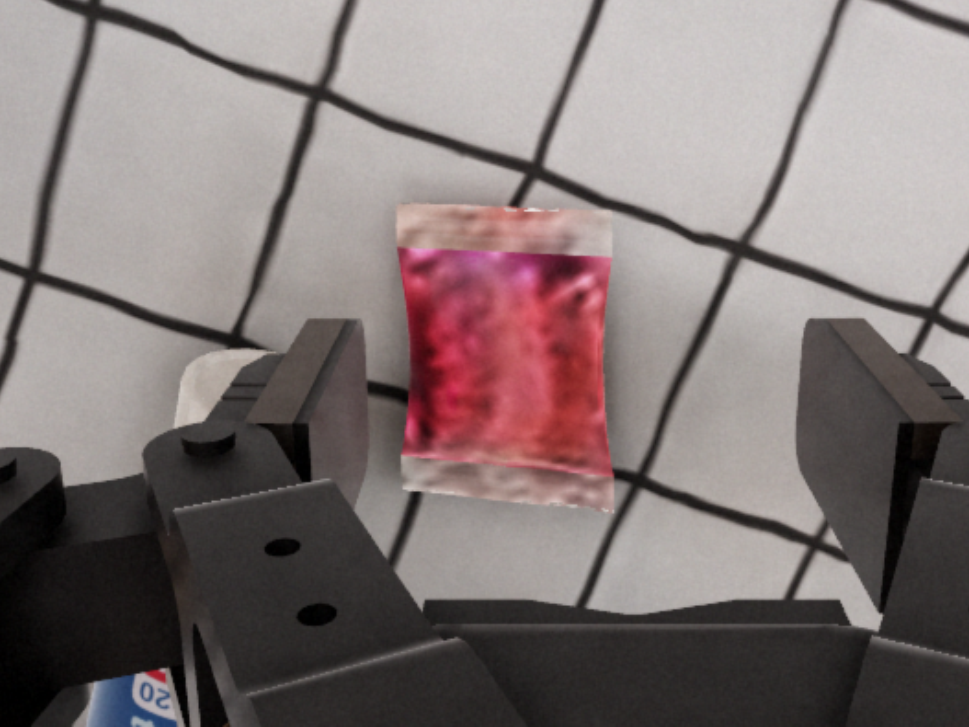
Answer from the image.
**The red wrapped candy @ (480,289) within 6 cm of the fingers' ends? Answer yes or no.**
Yes

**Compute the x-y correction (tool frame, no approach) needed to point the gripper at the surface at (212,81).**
Left 5.9 cm, then up 3.6 cm

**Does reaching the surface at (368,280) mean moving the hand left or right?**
Left

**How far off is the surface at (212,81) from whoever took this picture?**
Around 18.3 cm

